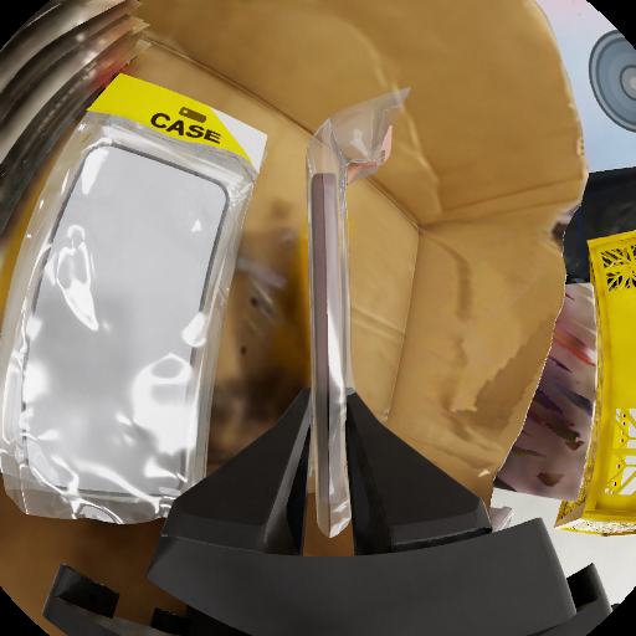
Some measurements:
[request] Compared with the clear bag at <365, 133>, is point <422, 210> farther from the camera?
[reply] yes
[request] Compared with point <529, 303>, is point <268, 538> farther from the camera?
[reply] no
[request] Compared with point <512, 378>, is point <210, 86> farther from the camera?
[reply] no
[request] Tell me the distance from the viewpoint to point <406, 148>.
[reply] About 20.6 centimetres.
[request] Tell me the distance from the camera to point <277, 404>.
[reply] Maybe 18.7 centimetres.
[request] Report the point-to-point distance between the clear bag at <365, 133> and point <406, 148>.
[reply] They're about 13.7 centimetres apart.
